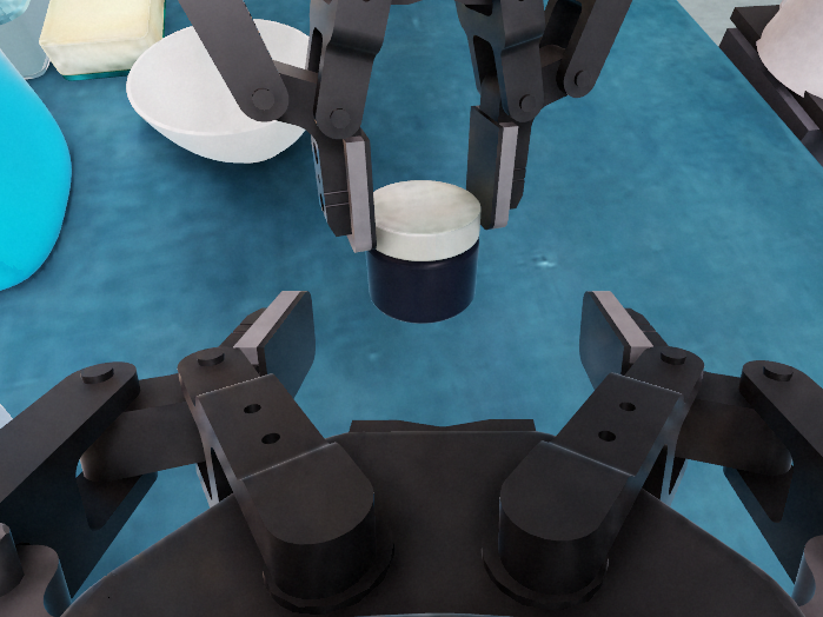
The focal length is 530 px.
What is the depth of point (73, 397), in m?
0.092
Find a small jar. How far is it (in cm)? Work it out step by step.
Position in the image: (405, 303)
Endpoints: (368, 290), (476, 277)
Size in pixels = sqrt((476 - 368)^2 + (290 - 277)^2) = 109 px
True size: about 3.9 cm
Distance from the camera = focal length * true size / size in pixels = 530 * 3.9 / 109 = 19.0 cm
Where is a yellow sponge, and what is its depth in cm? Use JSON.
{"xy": [79, 41], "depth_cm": 37.0}
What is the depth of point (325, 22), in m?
0.129
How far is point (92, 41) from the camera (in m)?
0.372
